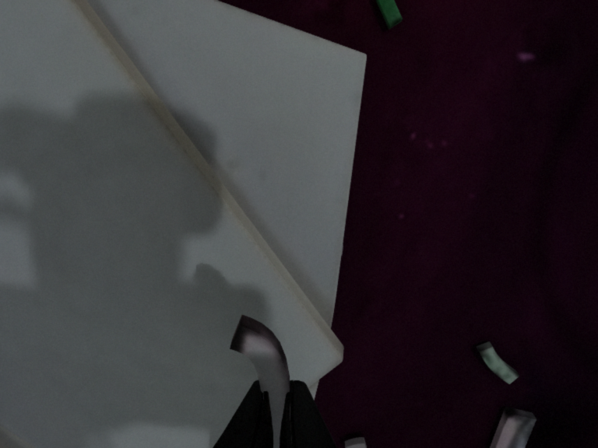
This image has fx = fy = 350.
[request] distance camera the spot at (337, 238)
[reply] 14.6 cm
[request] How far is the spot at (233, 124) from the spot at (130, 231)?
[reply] 5.7 cm
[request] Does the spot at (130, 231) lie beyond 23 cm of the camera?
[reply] no
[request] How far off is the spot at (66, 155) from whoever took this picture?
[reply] 12.7 cm
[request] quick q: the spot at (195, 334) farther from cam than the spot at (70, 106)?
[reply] yes
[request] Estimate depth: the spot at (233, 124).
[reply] 14.1 cm
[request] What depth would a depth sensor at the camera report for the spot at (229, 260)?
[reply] 13.2 cm
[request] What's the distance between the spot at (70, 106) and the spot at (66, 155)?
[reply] 1.8 cm
